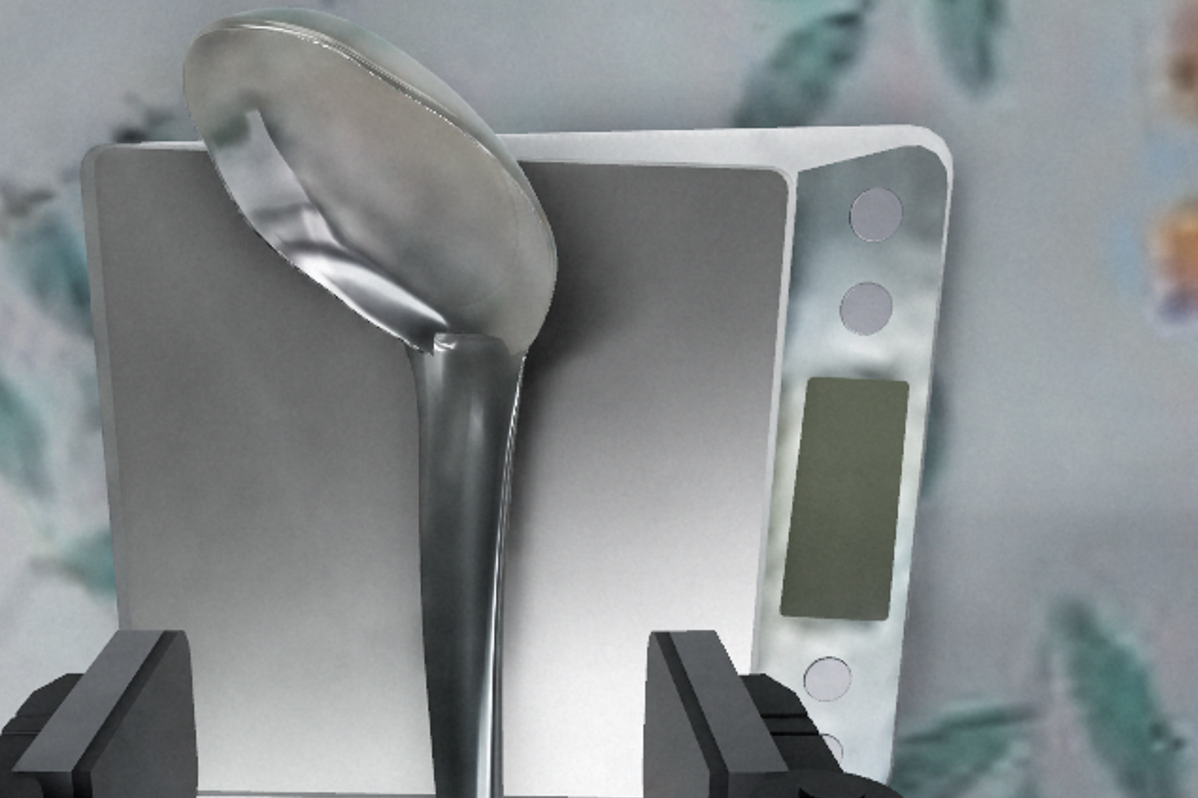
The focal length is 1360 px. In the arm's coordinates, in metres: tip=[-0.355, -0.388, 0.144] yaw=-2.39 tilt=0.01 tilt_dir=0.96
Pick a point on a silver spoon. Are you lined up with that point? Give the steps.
Silver spoon: pixel (376, 210)
Spot straight below the gripper: (436, 573)
Offset right in the picture ≈ -0.007 m
Offset up in the picture ≈ 0.051 m
Picture right, in the arm's axes = (cos(yaw), sin(yaw)) = (cos(-2.39), sin(-2.39)) = (-0.731, -0.683)
Picture up, in the arm's axes = (-sin(yaw), cos(yaw)) = (0.683, -0.731)
Move = offset right · picture right + offset up · picture up = -0.007 · (-0.731, -0.683) + 0.051 · (0.683, -0.731) = (0.040, -0.032) m
New position = tip + move = (-0.355, -0.388) + (0.040, -0.032) = (-0.315, -0.420) m
Length of the move = √(0.040² + (-0.032)²) = 0.051 m
Lined up (within 0.02 m)? 0.051 ≥ 0.02, so no
